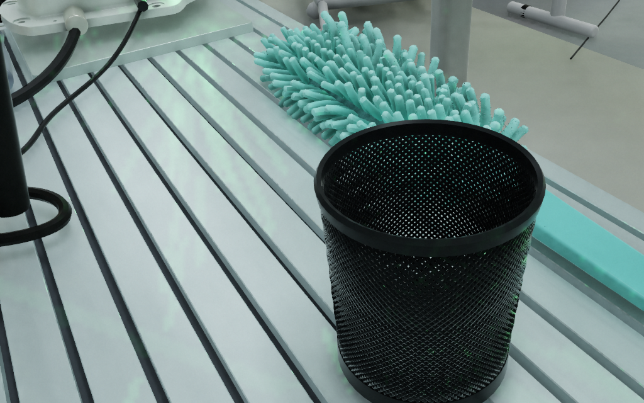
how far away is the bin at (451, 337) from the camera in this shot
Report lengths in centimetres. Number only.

23.2

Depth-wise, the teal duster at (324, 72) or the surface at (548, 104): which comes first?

teal duster at (324, 72)

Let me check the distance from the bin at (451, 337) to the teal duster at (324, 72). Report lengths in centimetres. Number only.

27.6

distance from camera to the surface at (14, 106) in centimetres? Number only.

54.1

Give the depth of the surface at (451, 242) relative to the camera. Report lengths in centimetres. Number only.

20.3

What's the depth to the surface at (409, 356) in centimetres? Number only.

24.0

